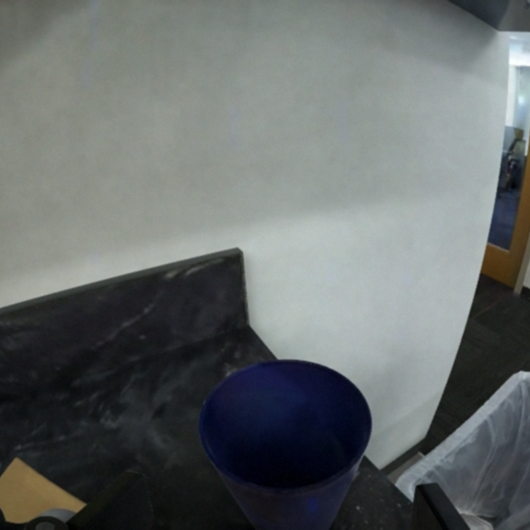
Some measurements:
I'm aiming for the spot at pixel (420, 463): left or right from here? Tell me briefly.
It's right for the spot at pixel (420, 463).
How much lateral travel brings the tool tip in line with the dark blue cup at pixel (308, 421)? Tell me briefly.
Probably 0.009 m right.
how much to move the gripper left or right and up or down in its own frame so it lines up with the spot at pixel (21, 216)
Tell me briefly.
It's 0.258 m left and 0.138 m up.
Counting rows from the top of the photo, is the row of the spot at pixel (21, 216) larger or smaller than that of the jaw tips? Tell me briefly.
The row number is smaller for the spot at pixel (21, 216).
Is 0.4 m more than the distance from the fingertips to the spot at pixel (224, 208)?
yep
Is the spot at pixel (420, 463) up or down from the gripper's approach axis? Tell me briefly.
Move the gripper down.
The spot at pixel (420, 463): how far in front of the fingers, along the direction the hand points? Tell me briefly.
Roughly 0.301 m.
